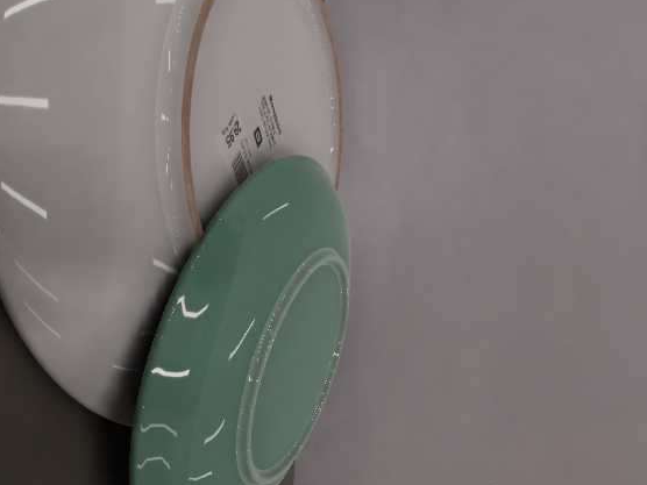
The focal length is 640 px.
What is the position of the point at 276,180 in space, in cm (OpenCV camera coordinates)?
(-1.5, -2.0, 20.9)

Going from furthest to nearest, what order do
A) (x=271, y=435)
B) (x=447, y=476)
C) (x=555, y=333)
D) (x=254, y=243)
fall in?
(x=447, y=476) > (x=555, y=333) > (x=271, y=435) > (x=254, y=243)

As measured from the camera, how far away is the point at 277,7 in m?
0.228

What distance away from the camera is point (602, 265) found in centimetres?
29.5

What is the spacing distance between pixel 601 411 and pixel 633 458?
0.99 inches

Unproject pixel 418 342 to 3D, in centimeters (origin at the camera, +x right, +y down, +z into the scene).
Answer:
(4.8, 5.1, 32.8)

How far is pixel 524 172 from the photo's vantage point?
306mm

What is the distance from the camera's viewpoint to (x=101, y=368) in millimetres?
179

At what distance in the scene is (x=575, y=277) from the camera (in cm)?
30.0

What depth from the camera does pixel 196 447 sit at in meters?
0.186

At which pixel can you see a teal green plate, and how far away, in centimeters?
[288, 309], 21.4 centimeters

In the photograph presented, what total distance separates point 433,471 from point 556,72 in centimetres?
20.5

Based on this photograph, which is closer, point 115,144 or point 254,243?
point 115,144

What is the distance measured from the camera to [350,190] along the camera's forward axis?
0.337 metres

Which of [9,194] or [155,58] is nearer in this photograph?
[9,194]

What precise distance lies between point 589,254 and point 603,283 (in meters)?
0.015

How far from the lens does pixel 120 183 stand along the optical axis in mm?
164

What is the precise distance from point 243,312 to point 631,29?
8.73 inches
